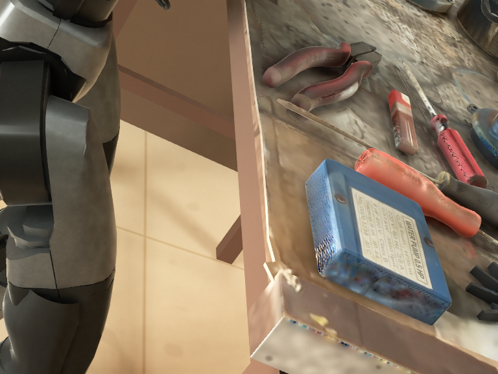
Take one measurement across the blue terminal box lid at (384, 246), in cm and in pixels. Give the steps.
Real size ≈ 9.5 cm
Edges: (308, 208), (444, 276)
Size in the image = √((444 - 308)² + (276 - 208)²) = 152 px
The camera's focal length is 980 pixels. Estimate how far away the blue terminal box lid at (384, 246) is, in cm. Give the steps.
Distance from the camera = focal length · real size / size in the image = 980 · 9.5 / 152 = 61.2 cm
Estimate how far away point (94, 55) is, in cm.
88.3
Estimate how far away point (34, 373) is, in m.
0.96
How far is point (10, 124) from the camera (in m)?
0.83
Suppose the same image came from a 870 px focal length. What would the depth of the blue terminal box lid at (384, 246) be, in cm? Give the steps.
Distance from the camera = focal length · real size / size in the image = 870 · 9.5 / 152 = 54.4 cm
